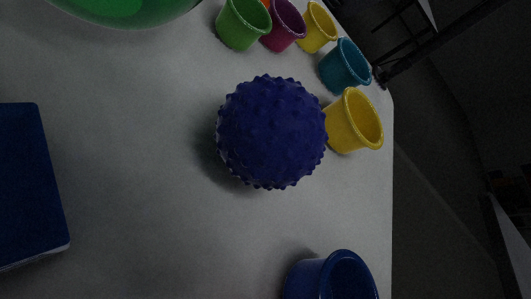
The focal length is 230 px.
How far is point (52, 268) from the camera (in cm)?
11.1
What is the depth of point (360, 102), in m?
0.316
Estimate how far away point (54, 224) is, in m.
0.078
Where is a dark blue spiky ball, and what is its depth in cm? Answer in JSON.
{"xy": [268, 127], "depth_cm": 13.5}
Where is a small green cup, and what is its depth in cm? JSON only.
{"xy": [242, 25], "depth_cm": 21.9}
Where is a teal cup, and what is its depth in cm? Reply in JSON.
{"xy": [332, 72], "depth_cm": 32.9}
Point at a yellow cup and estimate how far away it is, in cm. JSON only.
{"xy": [357, 124], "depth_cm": 33.1}
